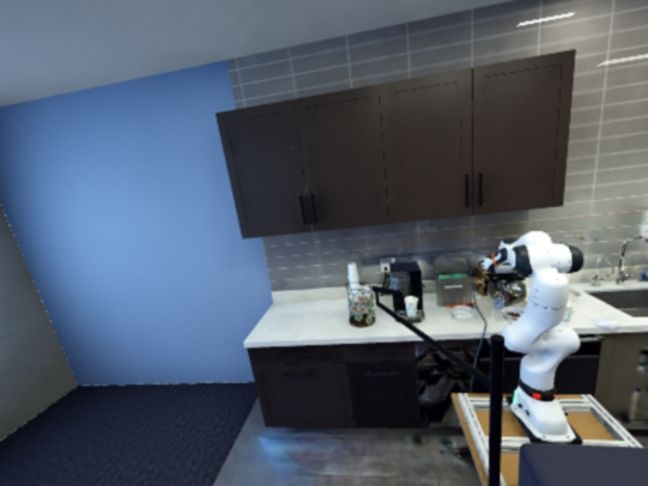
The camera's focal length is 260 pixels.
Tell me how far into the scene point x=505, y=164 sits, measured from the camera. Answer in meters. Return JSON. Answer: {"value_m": 1.55}
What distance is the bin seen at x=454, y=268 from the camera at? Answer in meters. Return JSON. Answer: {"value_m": 1.91}
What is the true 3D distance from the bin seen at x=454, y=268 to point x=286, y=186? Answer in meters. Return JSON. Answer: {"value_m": 1.35}
